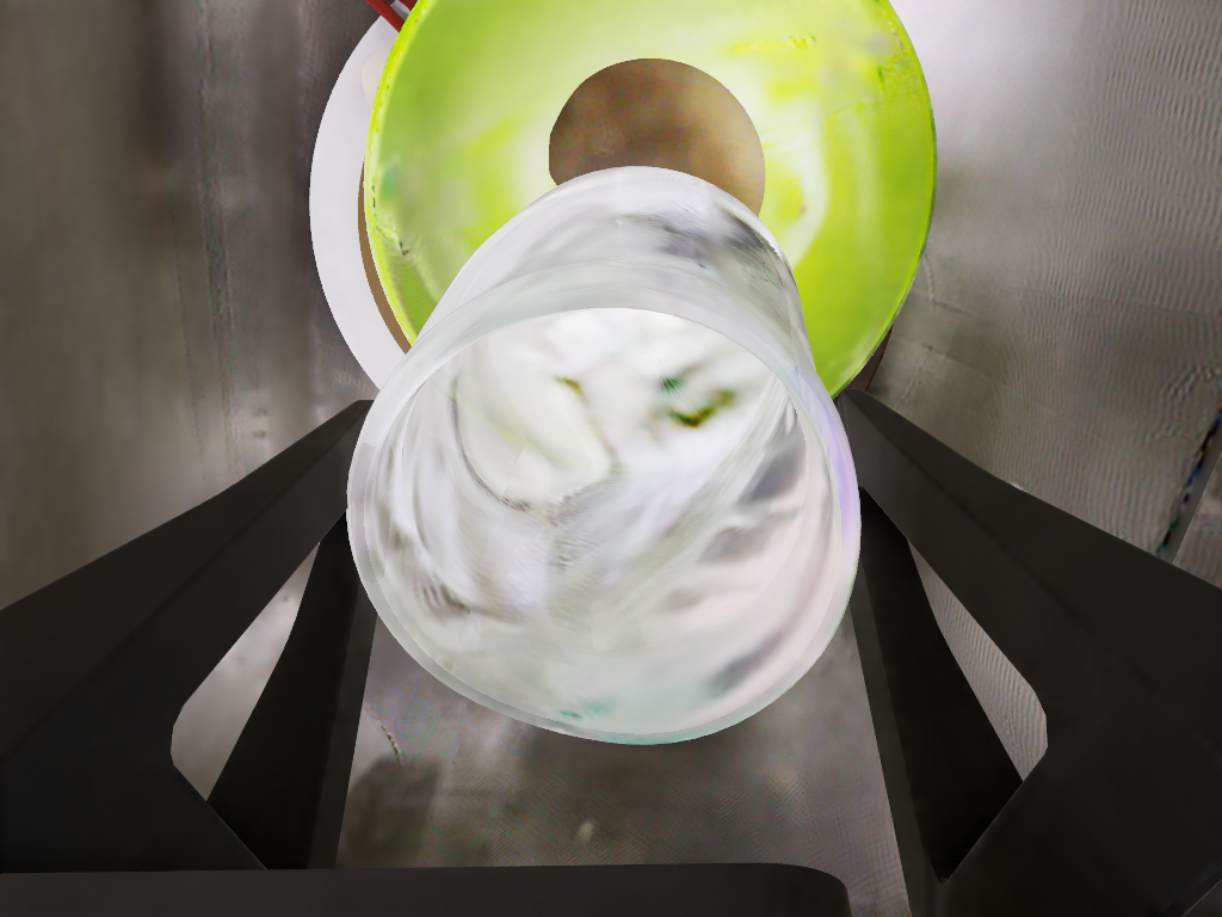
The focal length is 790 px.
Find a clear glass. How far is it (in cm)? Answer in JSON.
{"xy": [684, 462], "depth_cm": 21.2}
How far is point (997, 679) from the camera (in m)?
0.262
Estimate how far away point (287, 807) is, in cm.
9.5
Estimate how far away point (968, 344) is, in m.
0.282
